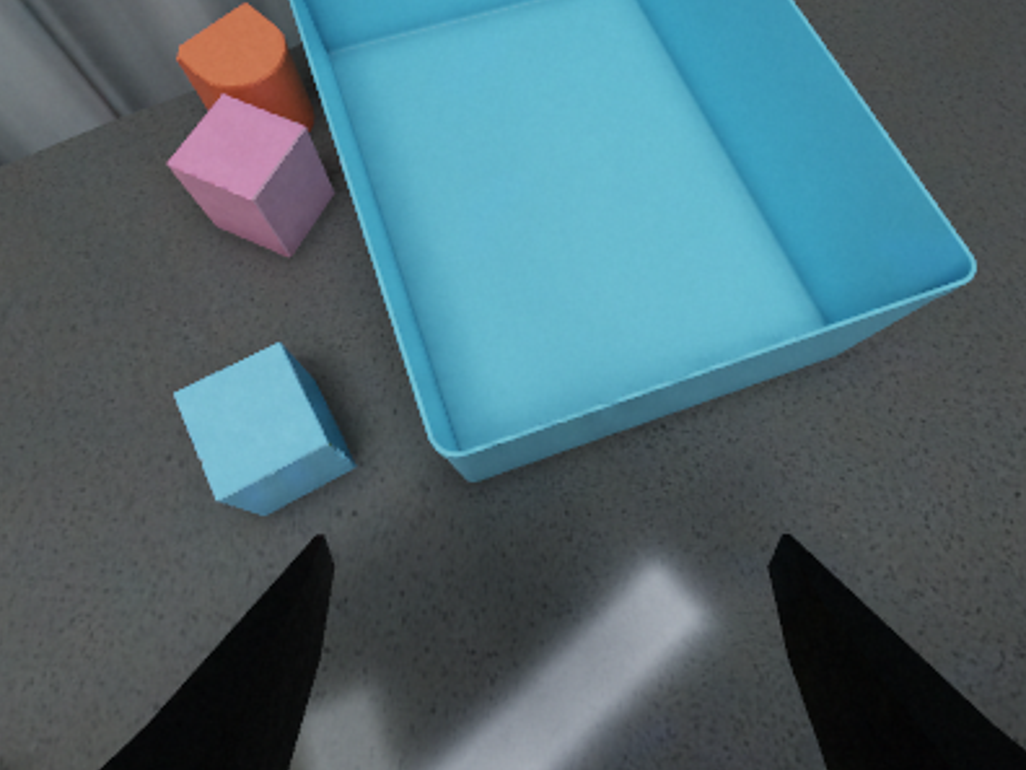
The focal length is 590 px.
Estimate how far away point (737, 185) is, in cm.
37.9
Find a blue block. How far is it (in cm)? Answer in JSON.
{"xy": [265, 408], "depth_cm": 27.5}
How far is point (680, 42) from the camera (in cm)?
39.6
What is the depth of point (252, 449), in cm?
26.9
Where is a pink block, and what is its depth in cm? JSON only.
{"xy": [234, 175], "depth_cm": 31.4}
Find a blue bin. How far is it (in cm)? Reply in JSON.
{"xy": [698, 219], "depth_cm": 37.0}
